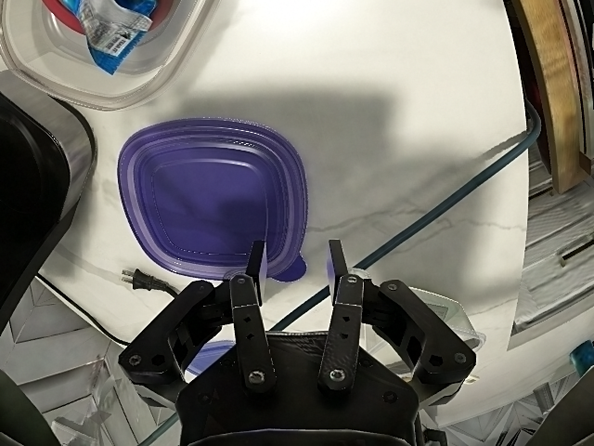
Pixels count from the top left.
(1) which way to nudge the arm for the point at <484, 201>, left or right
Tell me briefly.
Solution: Going by the photo, right.
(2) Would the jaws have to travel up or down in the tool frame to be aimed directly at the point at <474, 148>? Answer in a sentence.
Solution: It's up in the gripper's frame.
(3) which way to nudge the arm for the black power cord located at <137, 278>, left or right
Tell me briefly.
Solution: Going by the photo, left.
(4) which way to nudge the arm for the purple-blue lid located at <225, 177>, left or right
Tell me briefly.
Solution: Going by the photo, left.
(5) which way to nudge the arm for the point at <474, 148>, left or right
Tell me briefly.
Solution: Going by the photo, right.
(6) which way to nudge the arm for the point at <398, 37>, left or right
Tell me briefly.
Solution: Going by the photo, right.
